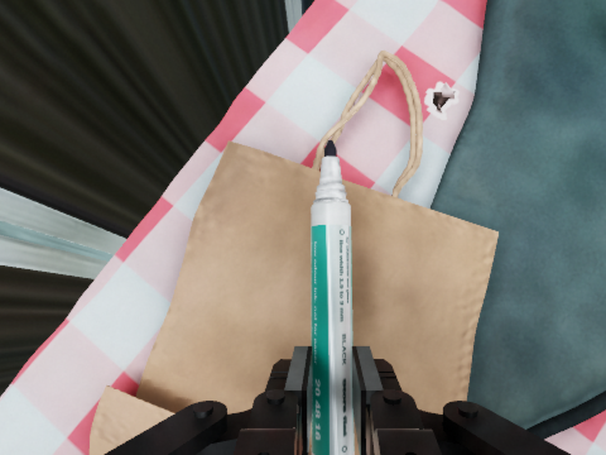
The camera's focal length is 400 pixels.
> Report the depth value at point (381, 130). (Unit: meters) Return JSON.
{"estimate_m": 0.233}
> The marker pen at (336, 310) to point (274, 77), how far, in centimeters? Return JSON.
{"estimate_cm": 16.0}
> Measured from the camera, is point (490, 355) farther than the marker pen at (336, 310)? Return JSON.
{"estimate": true}
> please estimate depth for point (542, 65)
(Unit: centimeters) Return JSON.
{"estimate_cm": 21.6}
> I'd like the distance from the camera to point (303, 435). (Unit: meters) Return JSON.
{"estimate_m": 0.117}
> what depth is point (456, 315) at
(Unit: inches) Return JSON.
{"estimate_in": 7.5}
